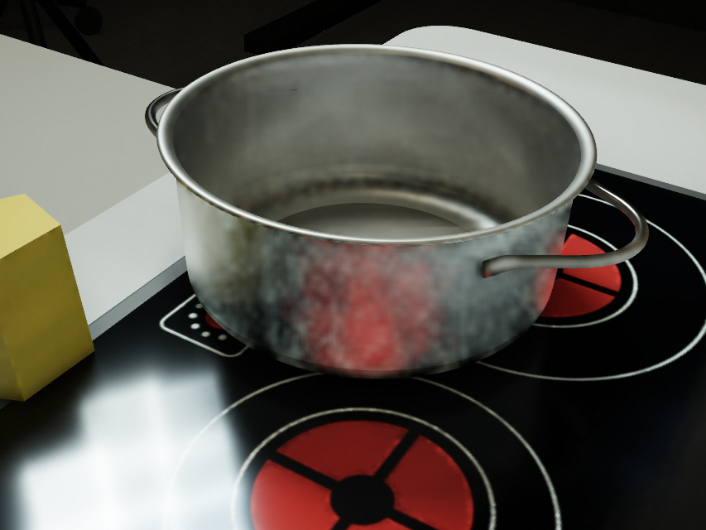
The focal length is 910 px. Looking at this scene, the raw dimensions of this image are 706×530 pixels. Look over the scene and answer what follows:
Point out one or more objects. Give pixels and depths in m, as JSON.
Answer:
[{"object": "pot", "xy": [432, 232], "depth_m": 0.305}]

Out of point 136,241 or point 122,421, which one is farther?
point 136,241

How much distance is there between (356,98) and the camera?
31.2 centimetres

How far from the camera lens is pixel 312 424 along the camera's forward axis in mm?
231

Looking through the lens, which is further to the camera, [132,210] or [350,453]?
[132,210]

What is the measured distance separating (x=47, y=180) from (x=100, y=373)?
36.8 cm

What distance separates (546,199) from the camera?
0.930 feet

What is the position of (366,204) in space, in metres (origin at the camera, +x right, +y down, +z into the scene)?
(0.005, -0.021, 0.318)

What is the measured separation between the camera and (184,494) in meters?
0.21

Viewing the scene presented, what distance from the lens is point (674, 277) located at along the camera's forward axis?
289 millimetres

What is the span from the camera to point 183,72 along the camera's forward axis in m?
1.80

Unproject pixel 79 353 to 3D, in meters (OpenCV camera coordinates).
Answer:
(-0.074, 0.024, 0.246)

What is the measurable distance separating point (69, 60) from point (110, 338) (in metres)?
0.54

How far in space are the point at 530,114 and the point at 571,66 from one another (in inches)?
6.85

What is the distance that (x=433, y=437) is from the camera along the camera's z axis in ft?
0.75

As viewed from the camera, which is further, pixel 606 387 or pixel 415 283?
pixel 606 387

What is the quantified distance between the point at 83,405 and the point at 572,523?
12.4 centimetres

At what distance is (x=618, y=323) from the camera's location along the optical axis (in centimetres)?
26.9
